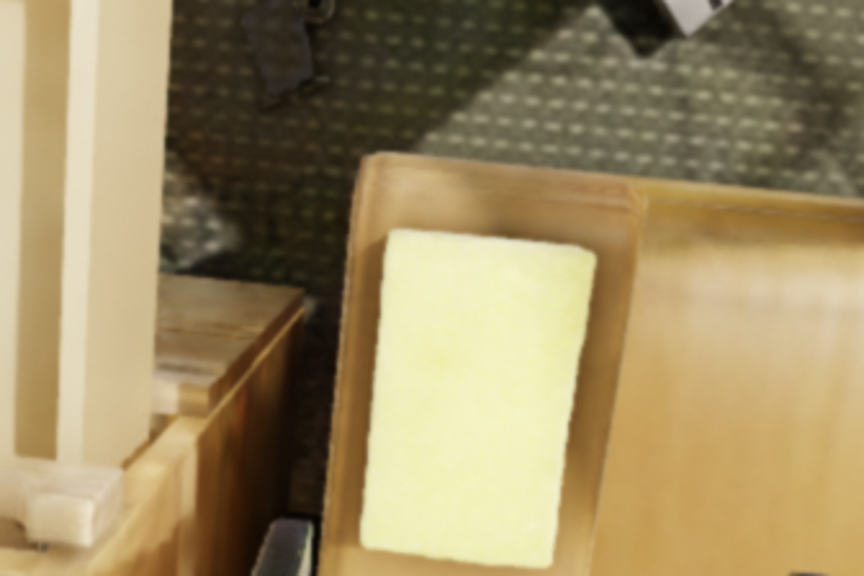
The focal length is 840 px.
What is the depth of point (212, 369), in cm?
53.2
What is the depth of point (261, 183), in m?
0.986
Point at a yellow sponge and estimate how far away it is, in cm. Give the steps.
Pixel: (482, 353)
Opposite edges: (456, 560), (492, 237)
Apparent size = √((492 − 456)² + (560 − 237)²) = 325 px
True size ≈ 11.4 cm
Distance from the camera = focal length × true size / apparent size = 840 × 11.4 / 325 = 29.5 cm
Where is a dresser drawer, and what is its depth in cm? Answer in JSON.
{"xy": [240, 320], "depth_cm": 69.4}
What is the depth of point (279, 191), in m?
0.987
